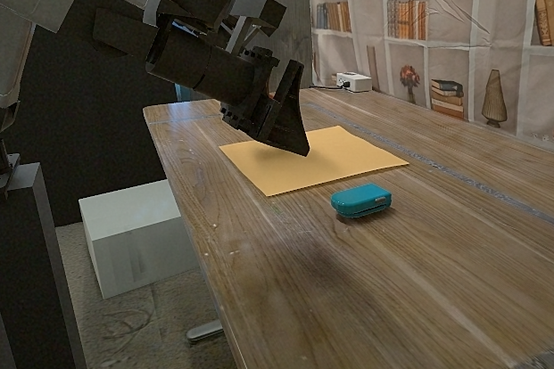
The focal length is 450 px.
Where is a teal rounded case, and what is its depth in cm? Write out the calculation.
Location: (350, 207)
Endpoints: (333, 208), (390, 193)
Apparent size = √((390 − 333)² + (208 − 193)²) = 59 px
Real size ≈ 9.3 cm
Depth = focal length × real size / apparent size = 450 × 9.3 / 59 = 70.9 cm
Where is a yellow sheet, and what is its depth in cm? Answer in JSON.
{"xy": [261, 168], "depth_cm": 86.9}
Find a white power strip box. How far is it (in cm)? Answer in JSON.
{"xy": [349, 80], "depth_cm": 153.9}
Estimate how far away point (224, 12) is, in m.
0.493
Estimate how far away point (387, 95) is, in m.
1.472
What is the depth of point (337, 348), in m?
0.429
